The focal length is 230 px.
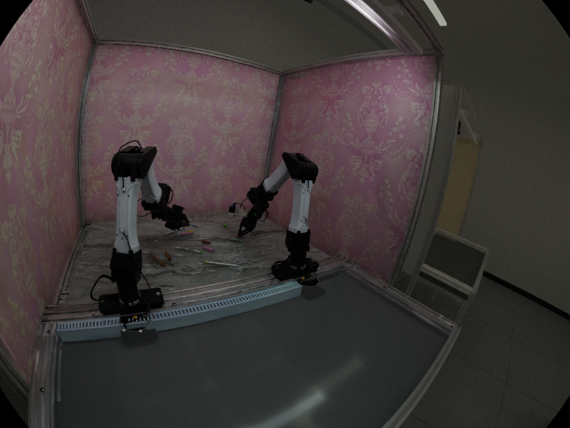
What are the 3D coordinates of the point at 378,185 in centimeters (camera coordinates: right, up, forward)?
(40.2, 12.3, 93.4)

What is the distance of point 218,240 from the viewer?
3.515 ft

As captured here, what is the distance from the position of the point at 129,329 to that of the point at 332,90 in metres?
1.319

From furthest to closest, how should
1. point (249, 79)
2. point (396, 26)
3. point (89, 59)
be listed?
point (249, 79)
point (89, 59)
point (396, 26)

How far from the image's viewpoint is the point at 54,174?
1.807ft

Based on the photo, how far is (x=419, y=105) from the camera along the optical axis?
28.93 inches

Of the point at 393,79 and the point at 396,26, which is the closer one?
the point at 396,26

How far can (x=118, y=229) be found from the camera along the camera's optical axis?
48.3cm

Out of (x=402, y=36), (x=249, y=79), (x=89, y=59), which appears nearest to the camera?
(x=402, y=36)

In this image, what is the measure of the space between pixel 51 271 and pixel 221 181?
1091mm

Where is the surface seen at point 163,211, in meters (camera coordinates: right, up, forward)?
(-0.442, 0.011, 0.758)

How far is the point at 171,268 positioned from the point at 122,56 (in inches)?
44.36

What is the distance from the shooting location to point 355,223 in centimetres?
104.1

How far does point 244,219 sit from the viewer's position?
3.325 feet

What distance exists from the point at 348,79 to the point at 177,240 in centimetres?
114.6

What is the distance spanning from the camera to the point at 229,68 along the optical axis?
118.1 centimetres

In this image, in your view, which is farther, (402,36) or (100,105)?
(100,105)

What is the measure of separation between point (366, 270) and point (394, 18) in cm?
100.0

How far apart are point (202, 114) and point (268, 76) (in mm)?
521

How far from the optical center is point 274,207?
155.0 cm

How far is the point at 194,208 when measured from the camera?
4.471 ft

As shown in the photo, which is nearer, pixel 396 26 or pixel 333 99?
pixel 396 26

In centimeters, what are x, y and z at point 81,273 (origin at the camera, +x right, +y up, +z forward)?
(-72.5, -20.7, 57.6)
